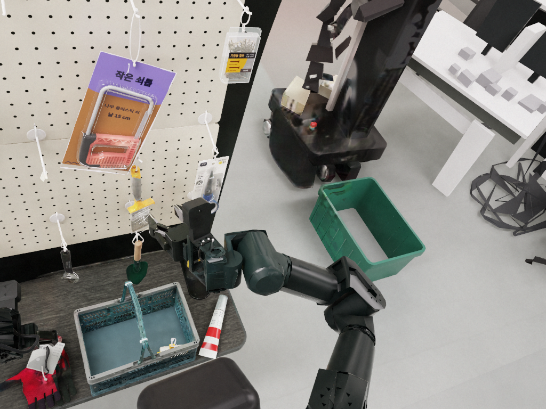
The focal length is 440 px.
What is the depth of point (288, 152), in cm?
289.9
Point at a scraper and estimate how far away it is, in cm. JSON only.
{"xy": [142, 214], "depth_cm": 104.9}
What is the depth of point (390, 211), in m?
2.636
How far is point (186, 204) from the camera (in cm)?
81.2
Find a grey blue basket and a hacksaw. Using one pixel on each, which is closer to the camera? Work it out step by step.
Grey blue basket: at (134, 342), depth ≈ 132.7 cm
Hacksaw: at (113, 91), depth ≈ 74.3 cm
Comparison: 74.3 < 132.7
Closer to the camera: hacksaw
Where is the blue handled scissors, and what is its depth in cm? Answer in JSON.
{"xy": [209, 186], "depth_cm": 107.5}
